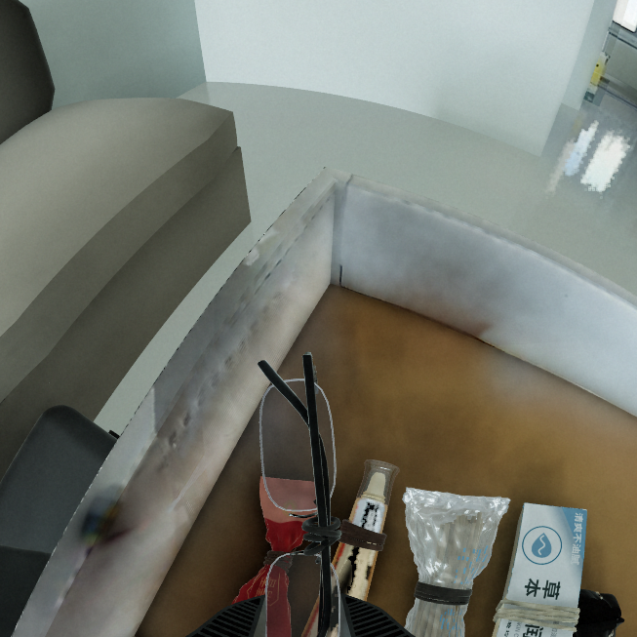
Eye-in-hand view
Operator: distance from the point at (350, 601) to the blue white ointment carton @ (543, 626)?
Robot: about 4.4 in
Operator: what depth is the blue white ointment carton @ (543, 626) at
Robot: about 4.8 in
Operator: Tell me the distance from the camera to the black rimless glasses @ (301, 614).
Robot: about 4.6 in
Operator: the point at (349, 537) vs the point at (108, 390), which is further away
Robot: the point at (108, 390)
Operator: How far does the camera sit from the point at (350, 601)?
Robot: about 4.6 in
Operator: Is the point at (96, 439) more distant from the camera than 33 in?
Robot: no
